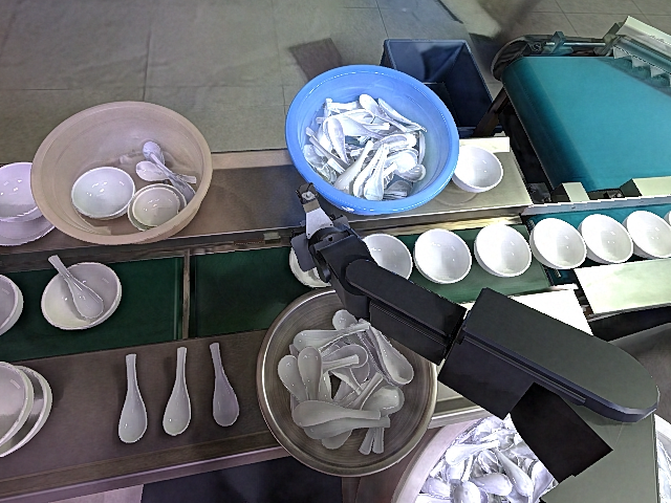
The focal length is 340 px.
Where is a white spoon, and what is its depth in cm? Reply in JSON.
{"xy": [312, 413], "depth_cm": 46.7}
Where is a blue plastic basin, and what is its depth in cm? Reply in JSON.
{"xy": [308, 106], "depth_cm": 65.5}
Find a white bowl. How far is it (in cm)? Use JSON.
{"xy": [58, 290], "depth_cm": 57.8}
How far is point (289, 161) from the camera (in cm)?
73.3
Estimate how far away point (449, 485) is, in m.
0.694
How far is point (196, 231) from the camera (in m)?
0.646
